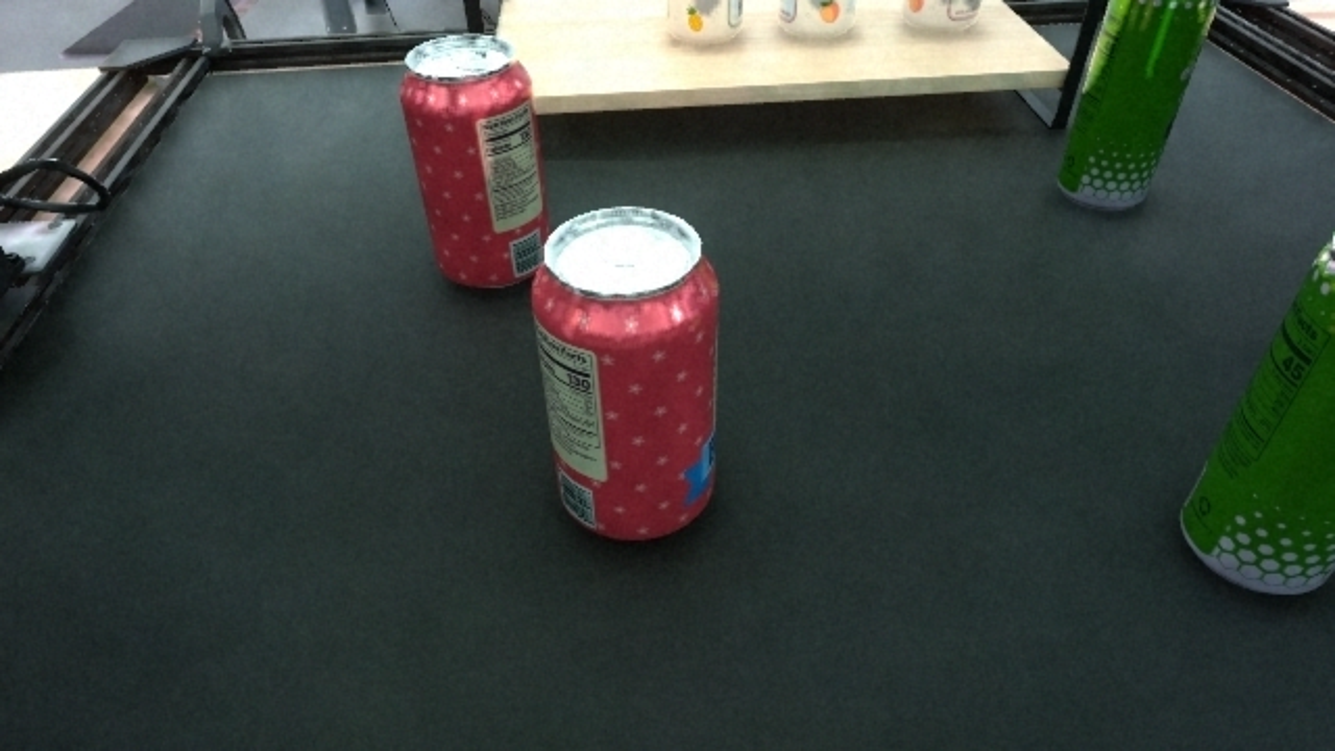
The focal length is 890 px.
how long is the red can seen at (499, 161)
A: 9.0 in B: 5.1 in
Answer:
B
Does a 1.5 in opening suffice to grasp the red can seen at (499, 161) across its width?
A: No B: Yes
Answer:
A
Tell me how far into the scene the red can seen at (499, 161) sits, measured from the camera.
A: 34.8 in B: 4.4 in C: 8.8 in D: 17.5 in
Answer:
D
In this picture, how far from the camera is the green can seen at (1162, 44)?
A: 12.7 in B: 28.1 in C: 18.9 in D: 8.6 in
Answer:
C
